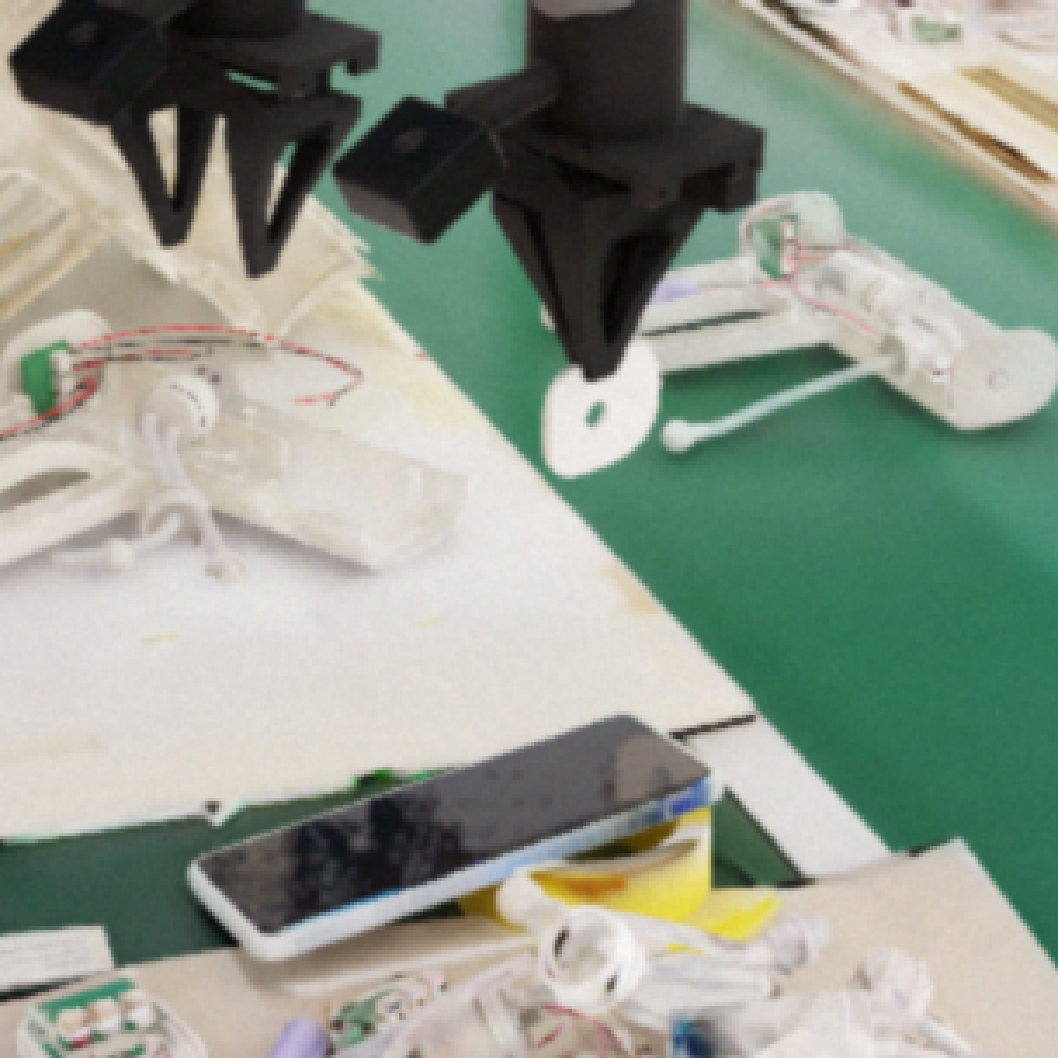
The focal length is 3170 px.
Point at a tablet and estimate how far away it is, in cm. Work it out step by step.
Position in the image: (518, 792)
Endpoints: (218, 915), (692, 752)
Size in the image = sqrt((692 - 218)**2 + (915 - 752)**2) = 501 px
Actual size ~ 16.7 cm
Depth = focal length * actual size / size in the image = 3170 * 16.7 / 501 = 105.7 cm
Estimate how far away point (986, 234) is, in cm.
176.3
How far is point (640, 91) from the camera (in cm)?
108.6
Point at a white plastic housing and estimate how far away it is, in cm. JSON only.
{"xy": [105, 417], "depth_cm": 136.6}
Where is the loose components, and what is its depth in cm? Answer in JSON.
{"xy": [622, 959], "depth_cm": 89.1}
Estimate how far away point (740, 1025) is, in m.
0.905
